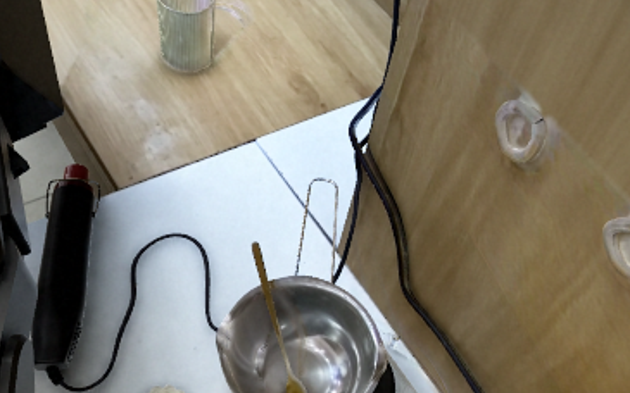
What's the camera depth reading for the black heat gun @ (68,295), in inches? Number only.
24.1

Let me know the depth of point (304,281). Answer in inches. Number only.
22.0

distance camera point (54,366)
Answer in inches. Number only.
23.0

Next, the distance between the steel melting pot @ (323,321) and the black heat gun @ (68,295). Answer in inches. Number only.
9.2

